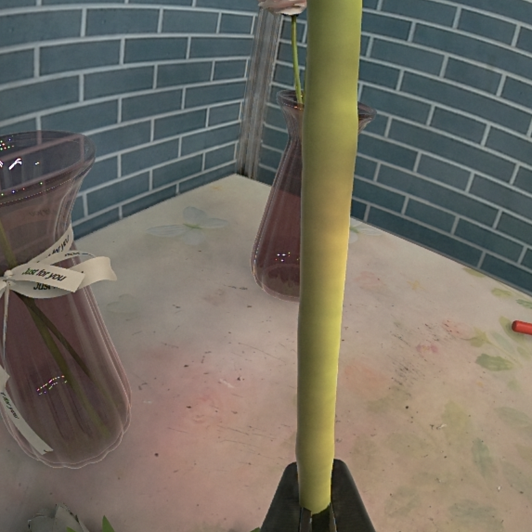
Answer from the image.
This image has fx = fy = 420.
- From the wrist camera view, is the reddish glass vase @ (22, 290) on the gripper's left side?
- Yes
- tcp to the reddish glass vase @ (22, 290) along the approach axis, how far
Tell me briefly.
- Approx. 8.5cm.
